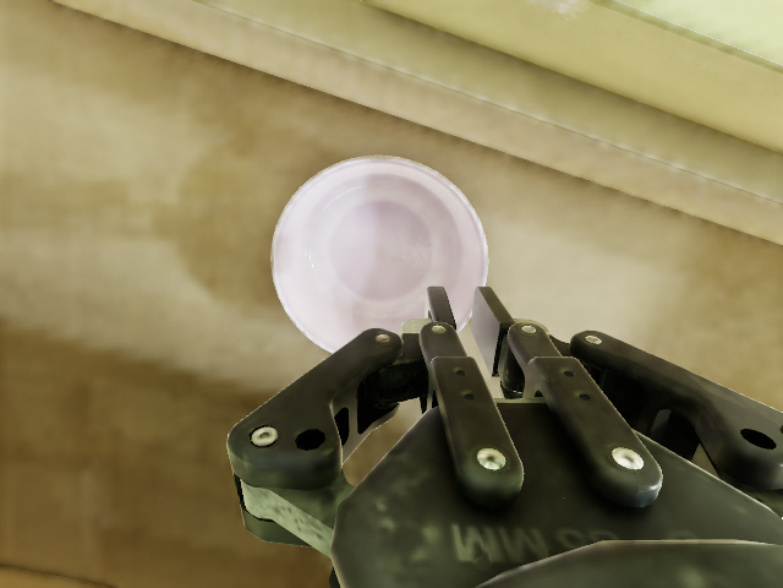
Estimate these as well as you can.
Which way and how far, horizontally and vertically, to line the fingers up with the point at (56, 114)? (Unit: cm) 21.6 centimeters to the left / 7.8 centimeters up.
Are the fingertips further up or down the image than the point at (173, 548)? Up.
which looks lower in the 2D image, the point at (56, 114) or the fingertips The fingertips.
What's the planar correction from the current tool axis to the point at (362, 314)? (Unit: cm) 4.6 centimeters to the left / 4.0 centimeters down.
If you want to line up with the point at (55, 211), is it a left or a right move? Left.
